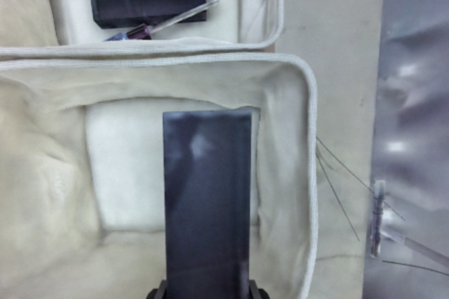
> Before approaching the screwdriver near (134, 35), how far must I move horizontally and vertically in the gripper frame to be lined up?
Left: 3.9 inches, up: 10.5 inches.
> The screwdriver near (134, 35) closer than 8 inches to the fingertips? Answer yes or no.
No.
